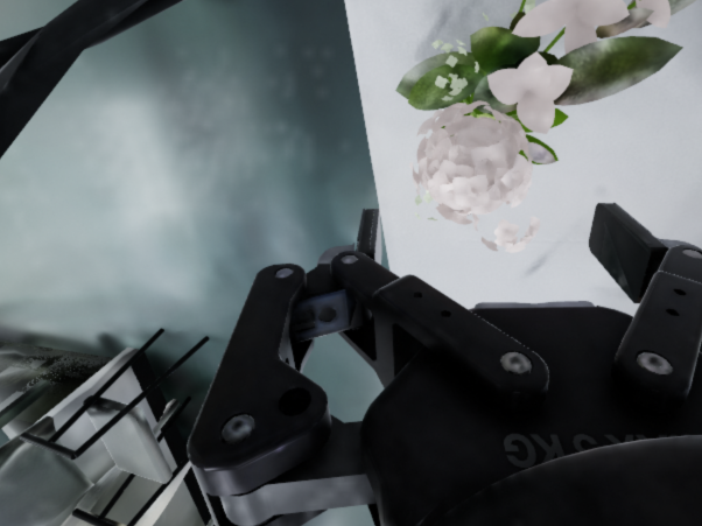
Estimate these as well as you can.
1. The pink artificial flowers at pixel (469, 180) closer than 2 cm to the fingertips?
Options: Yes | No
No
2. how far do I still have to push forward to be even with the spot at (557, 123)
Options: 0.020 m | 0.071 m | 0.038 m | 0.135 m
0.135 m
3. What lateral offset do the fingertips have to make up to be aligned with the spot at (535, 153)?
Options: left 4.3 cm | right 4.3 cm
right 4.3 cm
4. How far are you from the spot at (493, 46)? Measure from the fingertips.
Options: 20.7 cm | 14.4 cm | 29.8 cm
14.4 cm
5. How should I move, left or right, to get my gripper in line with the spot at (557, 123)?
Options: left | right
right
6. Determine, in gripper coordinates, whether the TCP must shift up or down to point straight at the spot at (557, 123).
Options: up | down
up
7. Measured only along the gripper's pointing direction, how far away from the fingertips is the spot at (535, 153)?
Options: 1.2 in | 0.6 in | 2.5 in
2.5 in
